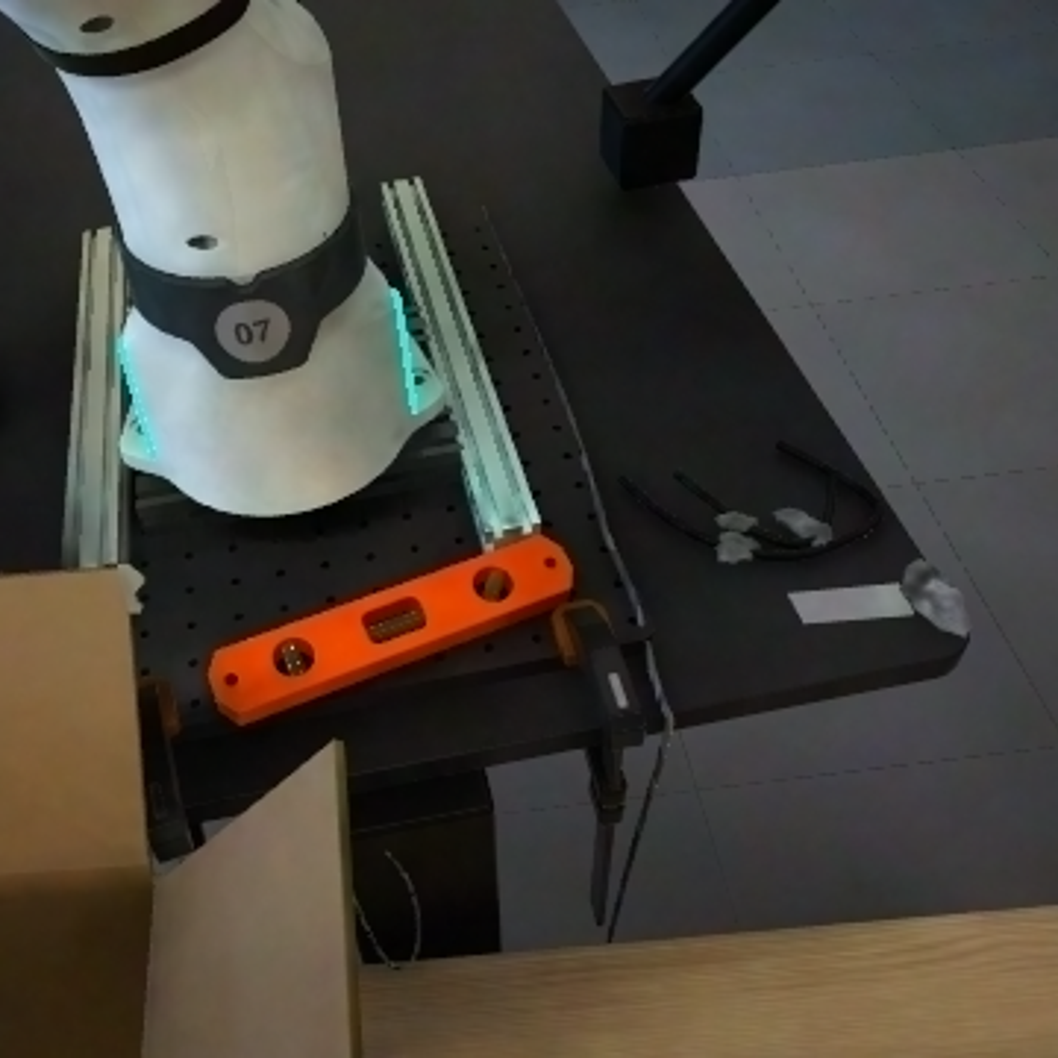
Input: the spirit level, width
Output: 38 mm.
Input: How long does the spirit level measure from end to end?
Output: 193 mm.
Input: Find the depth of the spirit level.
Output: 567 mm.
